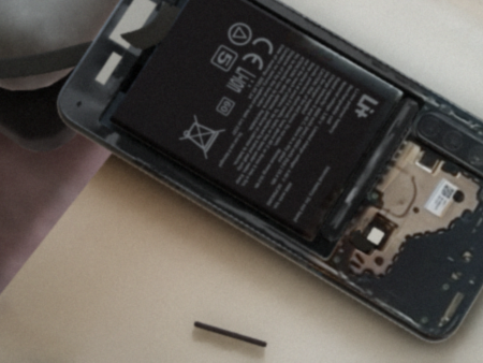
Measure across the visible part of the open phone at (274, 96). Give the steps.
Real size: about 6.1 cm
Edges: (220, 187), (310, 37)
Size in pixels = sqrt((310 - 220)^2 + (187 - 37)^2) = 175 px
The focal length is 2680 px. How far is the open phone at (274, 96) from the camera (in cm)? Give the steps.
Depth = focal length * real size / size in pixels = 2680 * 6.1 / 175 = 93.4 cm
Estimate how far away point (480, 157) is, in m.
0.901
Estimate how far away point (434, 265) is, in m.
0.893
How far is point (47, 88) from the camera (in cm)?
154.2
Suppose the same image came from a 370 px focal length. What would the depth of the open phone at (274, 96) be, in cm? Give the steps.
Depth = focal length * real size / size in pixels = 370 * 6.1 / 175 = 12.9 cm
